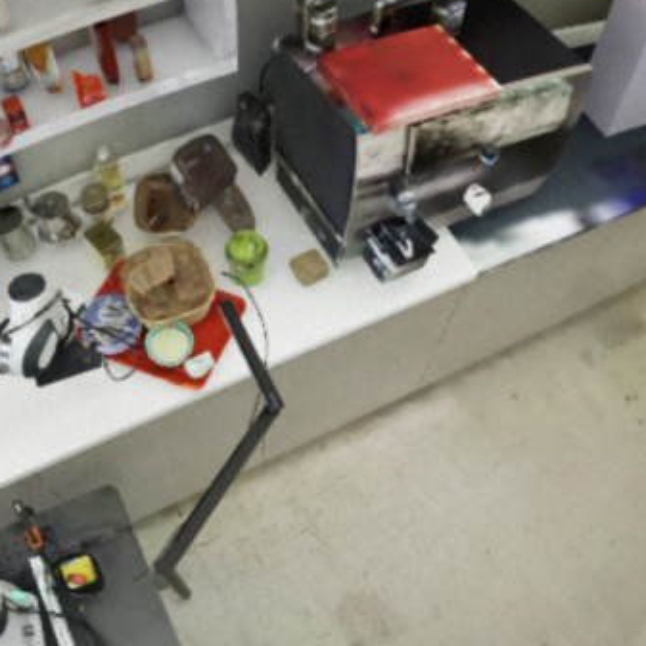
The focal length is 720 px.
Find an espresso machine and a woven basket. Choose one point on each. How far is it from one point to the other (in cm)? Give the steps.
Espresso machine: pixel (434, 161), depth ≈ 140.1 cm
Woven basket: pixel (163, 315), depth ≈ 169.6 cm
Difference across the image ≈ 65.9 cm
Depth difference = 169.6 − 140.1 = 29.5 cm
Distance = √(difference across the image² + depth difference²) = √(65.9² + 29.5²) = 72.2 cm
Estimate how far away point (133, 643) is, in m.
1.390
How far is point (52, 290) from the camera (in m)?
1.215
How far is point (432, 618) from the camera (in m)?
2.313
